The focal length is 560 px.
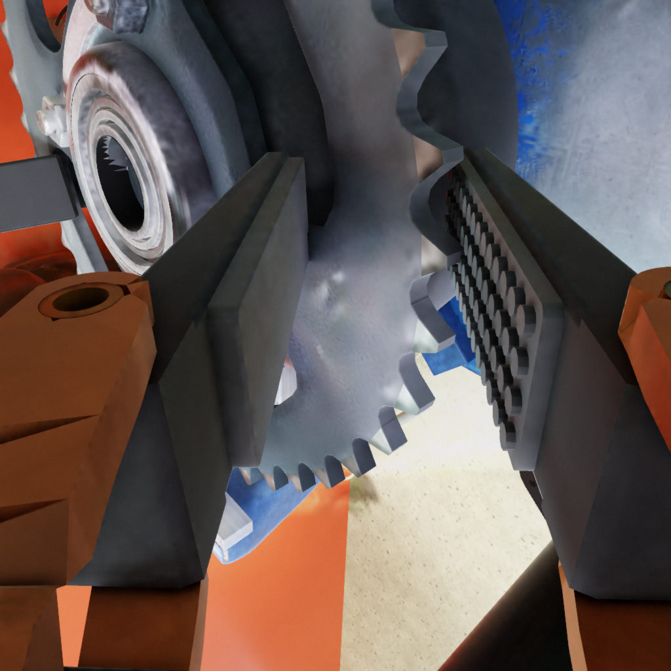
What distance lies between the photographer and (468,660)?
0.478 m

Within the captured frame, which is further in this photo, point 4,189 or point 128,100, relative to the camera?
point 4,189

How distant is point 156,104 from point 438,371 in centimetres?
30.5

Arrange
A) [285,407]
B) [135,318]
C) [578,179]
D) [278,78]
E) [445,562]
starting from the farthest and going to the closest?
[445,562] → [578,179] → [285,407] → [278,78] → [135,318]

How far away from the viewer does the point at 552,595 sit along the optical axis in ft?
1.681

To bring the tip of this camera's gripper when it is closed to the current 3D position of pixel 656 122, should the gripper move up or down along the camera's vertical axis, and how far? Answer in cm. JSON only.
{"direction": "up", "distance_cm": 7.2}

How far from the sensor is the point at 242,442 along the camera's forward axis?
0.060 meters

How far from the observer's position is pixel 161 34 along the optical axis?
12.2 cm

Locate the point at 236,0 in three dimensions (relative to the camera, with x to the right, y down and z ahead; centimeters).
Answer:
(-2.1, -7.2, 12.0)

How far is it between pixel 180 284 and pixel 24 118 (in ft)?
0.643

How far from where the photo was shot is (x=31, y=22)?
0.559ft

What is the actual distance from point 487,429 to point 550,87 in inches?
52.15

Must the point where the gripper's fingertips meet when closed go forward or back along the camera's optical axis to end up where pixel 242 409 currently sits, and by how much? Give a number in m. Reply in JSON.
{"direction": "back", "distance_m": 0.051}

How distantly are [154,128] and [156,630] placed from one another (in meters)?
0.106

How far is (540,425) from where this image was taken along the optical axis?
57 millimetres

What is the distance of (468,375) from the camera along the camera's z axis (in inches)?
58.68

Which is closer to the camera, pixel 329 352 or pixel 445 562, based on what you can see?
pixel 329 352

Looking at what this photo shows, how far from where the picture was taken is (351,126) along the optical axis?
9.2 centimetres

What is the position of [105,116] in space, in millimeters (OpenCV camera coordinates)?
(-57, -55, 139)

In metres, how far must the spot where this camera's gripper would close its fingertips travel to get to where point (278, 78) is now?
0.037

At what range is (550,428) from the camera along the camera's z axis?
5.4cm

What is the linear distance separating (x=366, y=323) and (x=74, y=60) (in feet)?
0.386

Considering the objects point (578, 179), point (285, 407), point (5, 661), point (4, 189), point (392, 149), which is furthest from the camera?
point (578, 179)

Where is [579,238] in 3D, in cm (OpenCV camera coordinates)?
(2.7, -1.1, 6.2)

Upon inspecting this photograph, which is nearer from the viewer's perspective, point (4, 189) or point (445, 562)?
point (4, 189)

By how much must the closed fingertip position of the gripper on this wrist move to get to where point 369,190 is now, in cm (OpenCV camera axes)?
(-0.2, 0.0, -1.5)

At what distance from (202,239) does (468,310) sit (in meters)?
0.041
